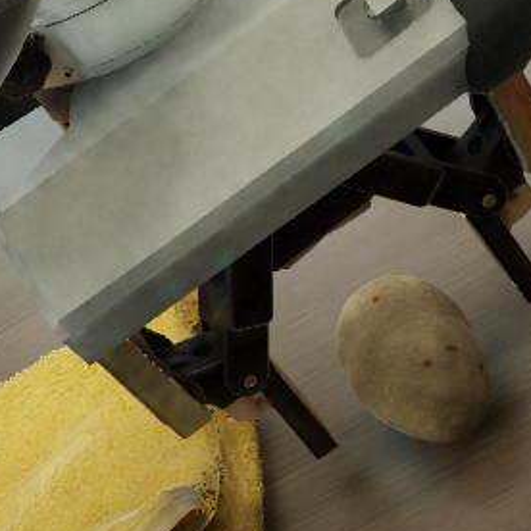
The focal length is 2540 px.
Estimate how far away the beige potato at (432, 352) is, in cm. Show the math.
Real size ≈ 3.8 cm
Endpoints: (352, 386), (476, 334)
Apparent size = √((476 - 352)² + (386 - 334)²) = 134 px
Depth = focal length · real size / apparent size = 2540 · 3.8 / 134 = 72.0 cm
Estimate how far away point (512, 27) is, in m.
0.554
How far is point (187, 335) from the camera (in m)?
0.816
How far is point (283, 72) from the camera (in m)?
0.568
